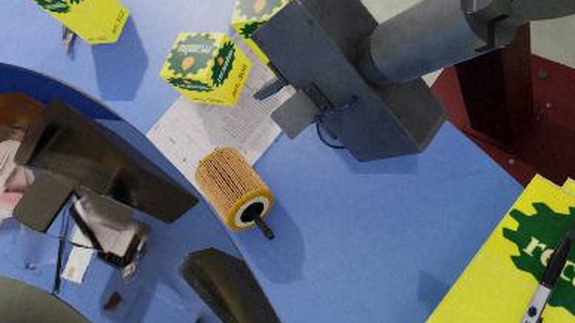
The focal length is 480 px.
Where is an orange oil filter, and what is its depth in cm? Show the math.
Pixel: (233, 186)
Opposite edges: (207, 155), (273, 238)
Apparent size = √((273 − 207)² + (238 − 155)²) = 106 px
Physical size ≈ 13.3 cm
Distance = focal length × physical size / apparent size = 480 × 13.3 / 106 = 60.2 cm
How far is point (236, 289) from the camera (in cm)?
75.1
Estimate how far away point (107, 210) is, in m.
1.14
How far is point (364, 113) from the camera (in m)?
0.36
